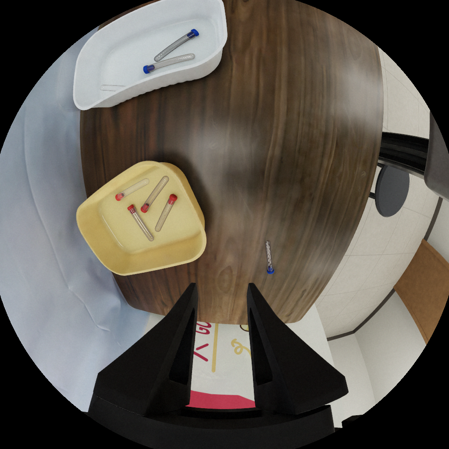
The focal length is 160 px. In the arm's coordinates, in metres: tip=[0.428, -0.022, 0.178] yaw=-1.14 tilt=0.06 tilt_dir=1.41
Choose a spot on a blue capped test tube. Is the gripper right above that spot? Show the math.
Blue capped test tube: at (178, 60)
Where the gripper would land: (229, 195)
Offset right in the picture ≈ -0.075 m
Offset up in the picture ≈ 0.226 m
Picture right, in the arm's axes = (cos(yaw), sin(yaw)) = (cos(-1.14), sin(-1.14)) = (0.418, -0.909)
Picture up, in the arm's axes = (-sin(yaw), cos(yaw)) = (0.909, 0.418)
Move = offset right × picture right + offset up × picture up = -0.075 × (0.418, -0.909) + 0.226 × (0.909, 0.418) = (0.174, 0.163) m
Goal = tip + move = (0.428, -0.022) + (0.174, 0.163) = (0.602, 0.141) m
Length of the move = √(0.174² + 0.163²) = 0.238 m
Lined up (within 0.02 m)? 0.238 ≥ 0.02, so no
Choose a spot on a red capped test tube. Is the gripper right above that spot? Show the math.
Red capped test tube: at (121, 194)
Where the gripper would land: (229, 195)
Offset right in the picture ≈ -0.191 m
Offset up in the picture ≈ 0.012 m
Picture right, in the arm's axes = (cos(yaw), sin(yaw)) = (cos(-1.14), sin(-1.14)) = (0.418, -0.909)
Picture up, in the arm's axes = (-sin(yaw), cos(yaw)) = (0.909, 0.418)
Move = offset right × picture right + offset up × picture up = -0.191 × (0.418, -0.909) + 0.012 × (0.909, 0.418) = (-0.069, 0.179) m
Goal = tip + move = (0.428, -0.022) + (-0.069, 0.179) = (0.359, 0.157) m
Length of the move = √((-0.069)² + 0.179²) = 0.192 m
Lined up (within 0.02 m)? 0.192 ≥ 0.02, so no
